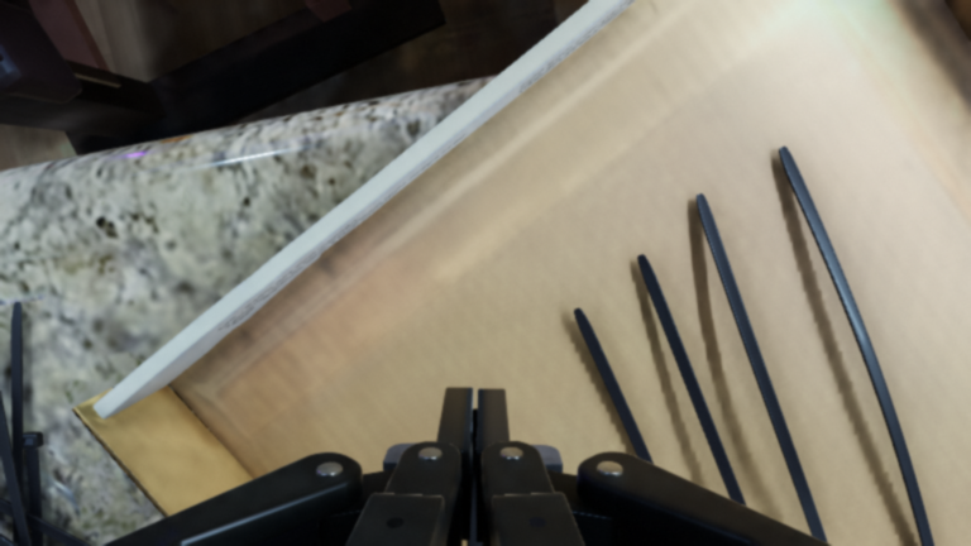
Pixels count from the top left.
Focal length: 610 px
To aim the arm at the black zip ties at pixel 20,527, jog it 185 mm to the left and 75 mm down.
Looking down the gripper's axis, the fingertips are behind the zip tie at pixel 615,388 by 67 mm.
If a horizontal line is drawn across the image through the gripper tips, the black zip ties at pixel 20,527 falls below it.
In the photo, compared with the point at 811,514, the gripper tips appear higher.
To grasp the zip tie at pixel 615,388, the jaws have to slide right.
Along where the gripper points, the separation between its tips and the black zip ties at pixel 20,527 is 68 mm.
